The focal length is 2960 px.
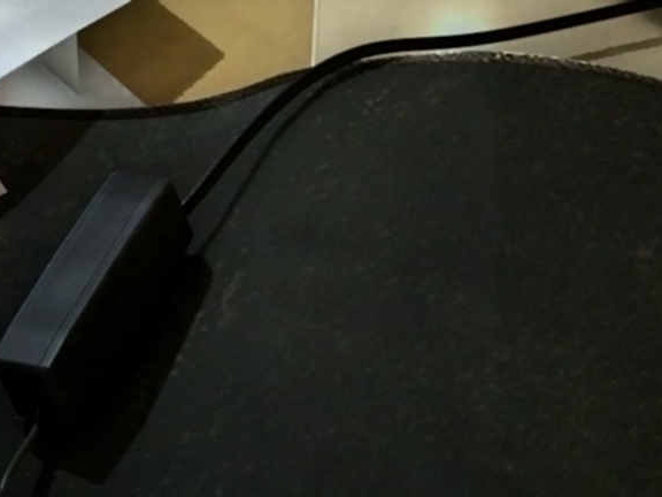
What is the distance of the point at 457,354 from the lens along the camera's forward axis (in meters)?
0.591

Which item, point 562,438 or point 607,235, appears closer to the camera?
point 562,438

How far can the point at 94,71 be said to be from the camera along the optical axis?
678 mm

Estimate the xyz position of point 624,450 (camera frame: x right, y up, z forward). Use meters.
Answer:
(0.057, -0.039, 0.577)

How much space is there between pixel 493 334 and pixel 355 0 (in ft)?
0.365

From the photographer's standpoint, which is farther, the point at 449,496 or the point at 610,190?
the point at 610,190

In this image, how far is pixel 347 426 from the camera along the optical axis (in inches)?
22.94

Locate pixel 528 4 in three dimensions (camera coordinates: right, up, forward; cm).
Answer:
(4.5, 5.6, 67.6)

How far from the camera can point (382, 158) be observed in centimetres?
63.2

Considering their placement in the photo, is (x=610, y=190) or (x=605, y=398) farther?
(x=610, y=190)

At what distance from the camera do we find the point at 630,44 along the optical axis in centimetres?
66.9

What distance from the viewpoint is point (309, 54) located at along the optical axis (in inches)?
27.09

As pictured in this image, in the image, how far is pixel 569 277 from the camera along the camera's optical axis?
60.7 cm

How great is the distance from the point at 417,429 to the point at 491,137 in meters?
0.082

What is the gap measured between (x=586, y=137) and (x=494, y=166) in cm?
2.3

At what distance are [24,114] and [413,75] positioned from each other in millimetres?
89

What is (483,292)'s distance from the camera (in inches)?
23.73
